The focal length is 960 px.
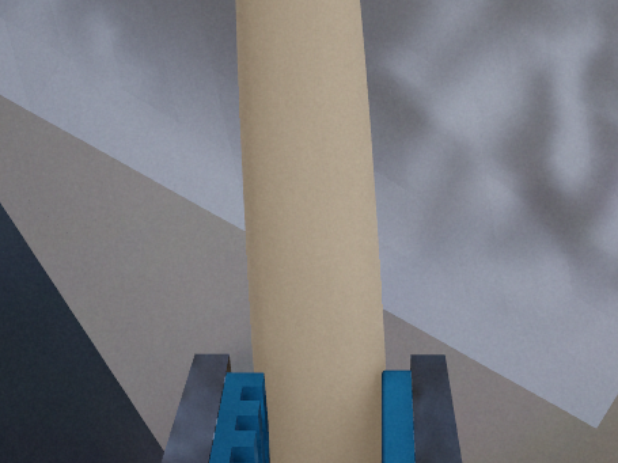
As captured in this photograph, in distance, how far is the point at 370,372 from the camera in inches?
3.88

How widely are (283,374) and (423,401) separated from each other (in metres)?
0.015

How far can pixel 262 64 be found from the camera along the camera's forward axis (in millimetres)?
92

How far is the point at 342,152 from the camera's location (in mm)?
93

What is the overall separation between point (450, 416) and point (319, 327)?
0.61 inches

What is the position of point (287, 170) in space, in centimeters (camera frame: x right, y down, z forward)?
(-0.2, -0.6, 9.4)

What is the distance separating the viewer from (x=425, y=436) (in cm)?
9.0

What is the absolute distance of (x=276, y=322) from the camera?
3.88 inches

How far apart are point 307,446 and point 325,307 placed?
1.5 cm

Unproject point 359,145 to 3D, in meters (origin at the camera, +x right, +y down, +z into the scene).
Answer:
(0.005, -0.008, 0.093)

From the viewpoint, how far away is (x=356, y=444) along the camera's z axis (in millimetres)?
100

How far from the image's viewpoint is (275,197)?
95mm

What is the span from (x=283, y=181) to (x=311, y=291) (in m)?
0.011

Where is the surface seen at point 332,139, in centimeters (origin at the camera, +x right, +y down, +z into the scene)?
(0.2, -0.9, 9.2)

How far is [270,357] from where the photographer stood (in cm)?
10.0

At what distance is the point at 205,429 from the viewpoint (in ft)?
0.303

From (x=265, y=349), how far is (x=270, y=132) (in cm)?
2.3

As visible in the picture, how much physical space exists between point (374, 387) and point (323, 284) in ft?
0.041
